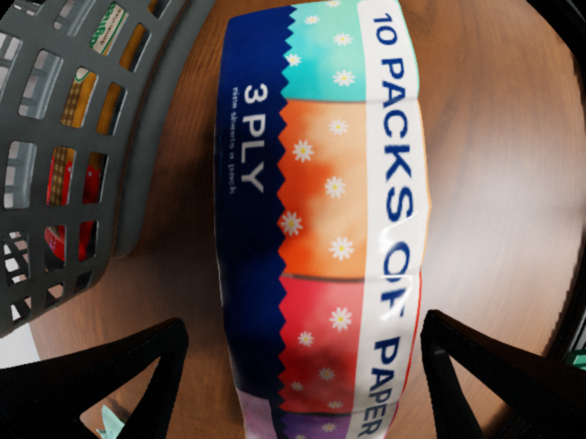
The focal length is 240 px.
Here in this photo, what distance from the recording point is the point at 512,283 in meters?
0.104

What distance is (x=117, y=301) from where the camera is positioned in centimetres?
16.7

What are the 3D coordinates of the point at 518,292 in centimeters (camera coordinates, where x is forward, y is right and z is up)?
(10.3, 14.3, -4.6)

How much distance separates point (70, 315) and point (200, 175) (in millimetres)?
267

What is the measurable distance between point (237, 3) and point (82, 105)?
13.2 centimetres

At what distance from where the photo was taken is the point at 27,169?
16.1 centimetres

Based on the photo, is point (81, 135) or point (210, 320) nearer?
point (81, 135)

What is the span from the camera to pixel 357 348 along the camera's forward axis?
0.210 ft

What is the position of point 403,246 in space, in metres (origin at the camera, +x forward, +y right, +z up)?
(0.063, 0.031, -0.007)

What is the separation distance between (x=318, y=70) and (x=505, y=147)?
0.403 feet

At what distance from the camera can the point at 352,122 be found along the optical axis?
68mm

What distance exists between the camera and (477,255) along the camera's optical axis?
0.360 feet

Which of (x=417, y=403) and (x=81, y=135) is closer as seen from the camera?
(x=81, y=135)

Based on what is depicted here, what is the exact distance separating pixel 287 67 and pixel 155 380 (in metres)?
0.121

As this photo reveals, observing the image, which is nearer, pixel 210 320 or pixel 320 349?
pixel 320 349

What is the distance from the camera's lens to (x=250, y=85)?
0.239 ft

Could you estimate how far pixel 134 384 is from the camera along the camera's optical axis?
0.175 meters
